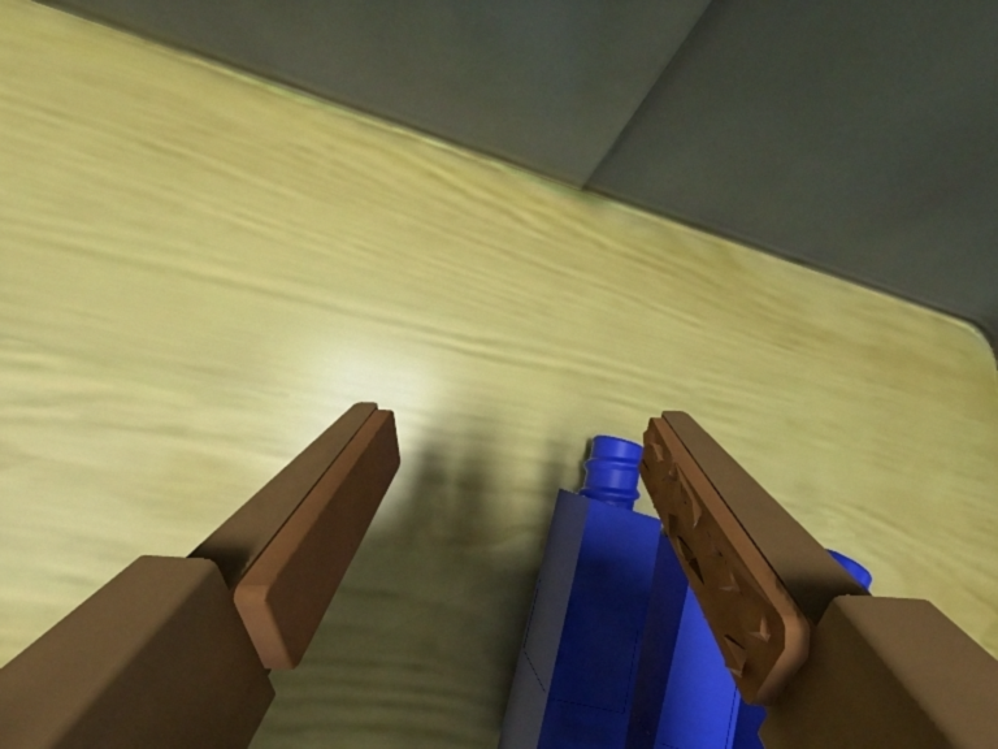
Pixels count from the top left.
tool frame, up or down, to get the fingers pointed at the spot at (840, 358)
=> down
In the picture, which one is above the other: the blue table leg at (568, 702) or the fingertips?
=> the fingertips
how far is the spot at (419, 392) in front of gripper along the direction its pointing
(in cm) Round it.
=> 8 centimetres
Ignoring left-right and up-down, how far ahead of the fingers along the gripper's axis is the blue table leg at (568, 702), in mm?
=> 8 millimetres
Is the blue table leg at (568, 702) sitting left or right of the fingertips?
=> right
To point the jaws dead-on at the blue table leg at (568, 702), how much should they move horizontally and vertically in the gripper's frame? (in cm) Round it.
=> right 2 centimetres, down 10 centimetres
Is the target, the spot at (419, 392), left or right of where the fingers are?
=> left
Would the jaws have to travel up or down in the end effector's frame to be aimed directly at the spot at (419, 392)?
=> down
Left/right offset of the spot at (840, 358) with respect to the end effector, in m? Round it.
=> right 0.18 metres
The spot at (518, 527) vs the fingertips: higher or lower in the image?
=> lower
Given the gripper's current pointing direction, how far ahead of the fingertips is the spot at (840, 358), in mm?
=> 147 millimetres
